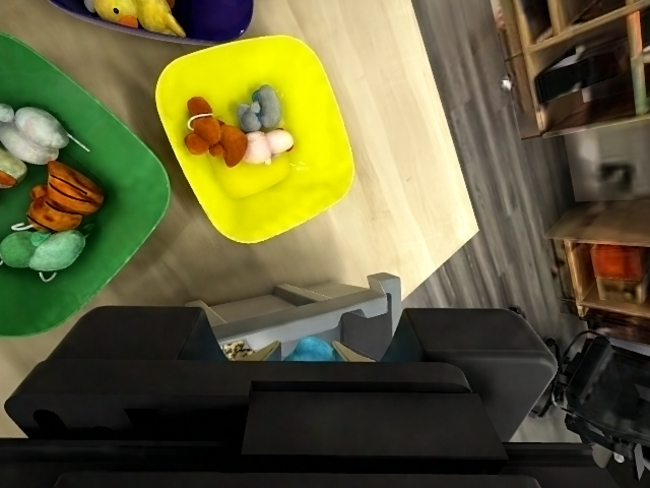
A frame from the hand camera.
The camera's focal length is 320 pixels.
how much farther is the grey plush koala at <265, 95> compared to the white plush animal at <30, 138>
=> 97 millimetres
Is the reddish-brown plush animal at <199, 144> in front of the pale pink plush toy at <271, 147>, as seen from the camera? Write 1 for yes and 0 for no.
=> 1
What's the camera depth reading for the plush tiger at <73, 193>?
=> 283 millimetres
